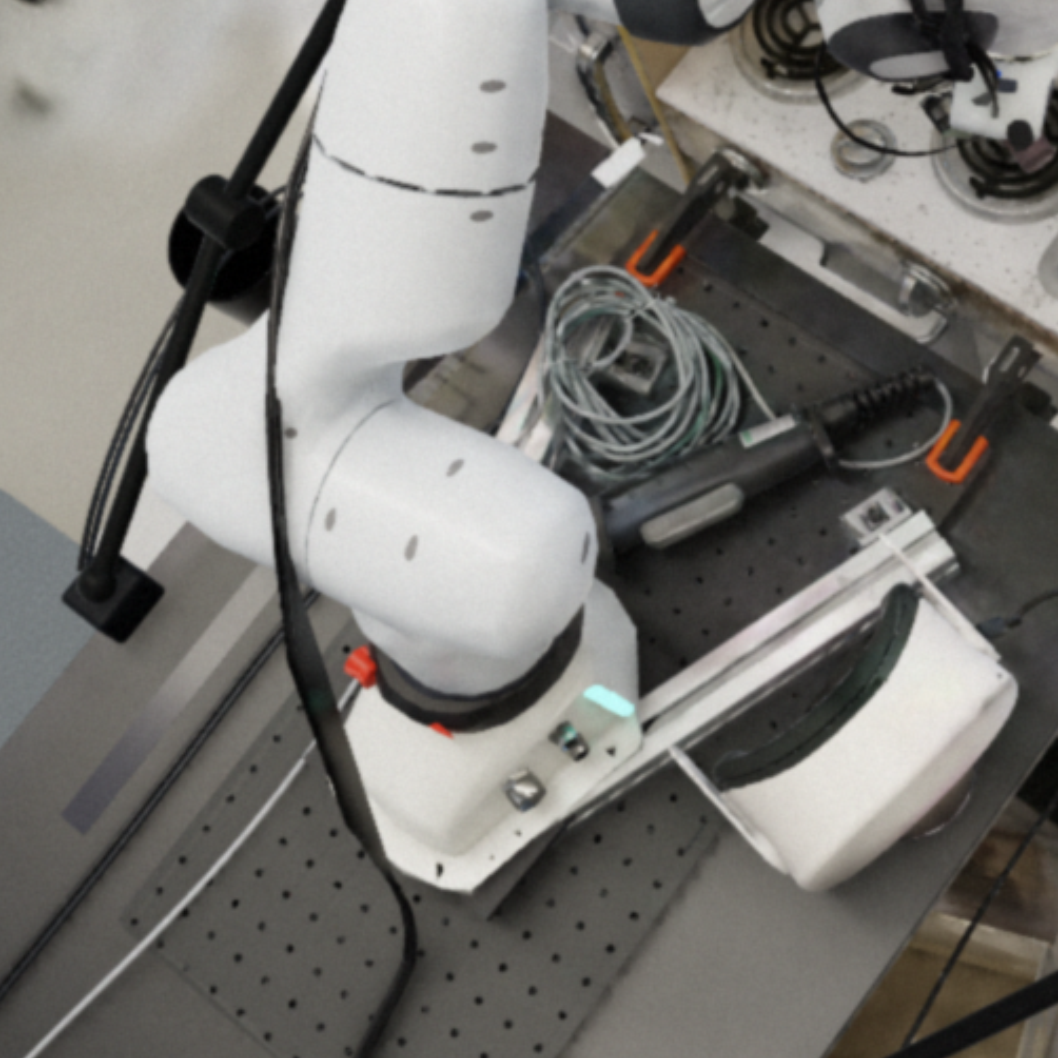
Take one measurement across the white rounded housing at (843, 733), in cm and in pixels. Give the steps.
Real size ≈ 18.5 cm
Edge pixels: (743, 834), (960, 615)
Size in pixels = √((960 − 743)² + (834 − 615)²) = 308 px
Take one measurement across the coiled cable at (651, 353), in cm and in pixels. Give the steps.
Real size ≈ 11.9 cm
Edge pixels: (552, 395), (707, 330)
Size in pixels = √((707 − 552)² + (395 − 330)²) = 168 px
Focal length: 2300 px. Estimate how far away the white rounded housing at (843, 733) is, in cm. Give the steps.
Depth = focal length × real size / size in pixels = 2300 × 18.5 / 308 = 138.1 cm
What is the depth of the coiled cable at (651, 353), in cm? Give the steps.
Depth = focal length × real size / size in pixels = 2300 × 11.9 / 168 = 162.9 cm
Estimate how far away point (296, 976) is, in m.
1.499
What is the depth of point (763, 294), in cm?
162.9
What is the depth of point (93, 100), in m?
2.683
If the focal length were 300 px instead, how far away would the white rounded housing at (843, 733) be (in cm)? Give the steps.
Depth = focal length × real size / size in pixels = 300 × 18.5 / 308 = 18.0 cm
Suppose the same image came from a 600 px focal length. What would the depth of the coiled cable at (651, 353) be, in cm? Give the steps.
Depth = focal length × real size / size in pixels = 600 × 11.9 / 168 = 42.5 cm
